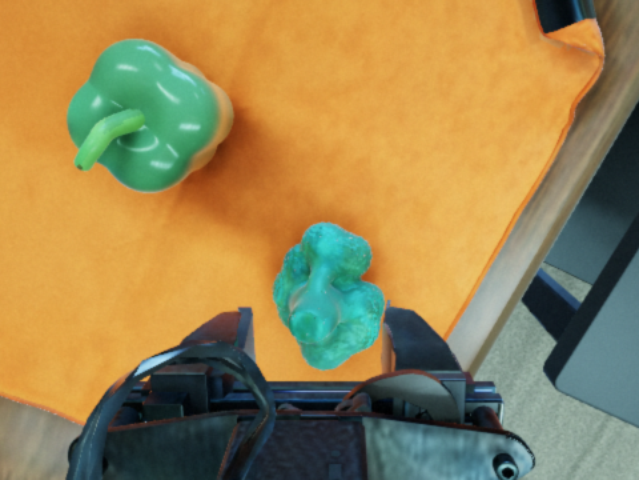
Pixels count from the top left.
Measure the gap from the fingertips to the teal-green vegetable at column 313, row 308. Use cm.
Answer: It's 1.1 centimetres.
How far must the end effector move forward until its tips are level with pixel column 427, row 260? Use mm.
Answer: Pixel column 427, row 260: 57 millimetres.
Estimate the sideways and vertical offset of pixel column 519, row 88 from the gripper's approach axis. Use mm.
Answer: It's 81 millimetres to the right and 82 millimetres up in the gripper's frame.
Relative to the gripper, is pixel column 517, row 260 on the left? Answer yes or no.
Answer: No
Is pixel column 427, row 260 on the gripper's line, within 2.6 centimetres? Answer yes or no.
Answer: No
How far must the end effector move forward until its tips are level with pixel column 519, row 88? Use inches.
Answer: Roughly 2.2 inches.
